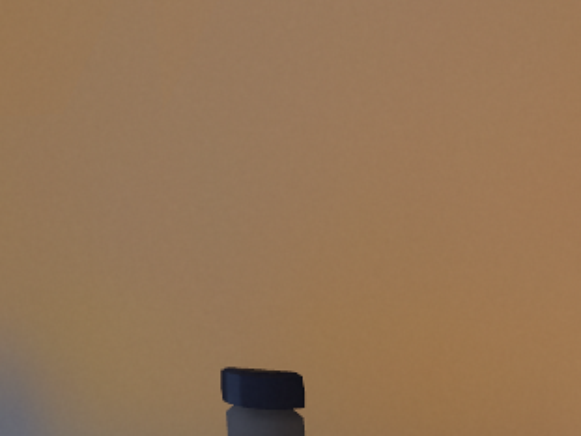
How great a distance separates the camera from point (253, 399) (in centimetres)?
36.4

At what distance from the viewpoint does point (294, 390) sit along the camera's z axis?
36.1 cm

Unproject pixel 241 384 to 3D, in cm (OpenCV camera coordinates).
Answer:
(-1.8, 6.2, 36.6)

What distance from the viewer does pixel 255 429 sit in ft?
1.205

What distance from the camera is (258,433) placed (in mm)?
367

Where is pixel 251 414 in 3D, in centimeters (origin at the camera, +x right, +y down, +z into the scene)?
(-1.5, 7.4, 36.8)

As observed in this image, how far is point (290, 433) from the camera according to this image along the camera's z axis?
0.365m

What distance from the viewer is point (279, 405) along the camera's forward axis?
0.362 m

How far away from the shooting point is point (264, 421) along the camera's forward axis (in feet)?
1.199

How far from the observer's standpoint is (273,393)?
0.362 m

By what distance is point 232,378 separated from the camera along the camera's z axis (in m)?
0.368

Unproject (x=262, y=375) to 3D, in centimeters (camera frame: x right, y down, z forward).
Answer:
(-1.0, 5.8, 36.2)
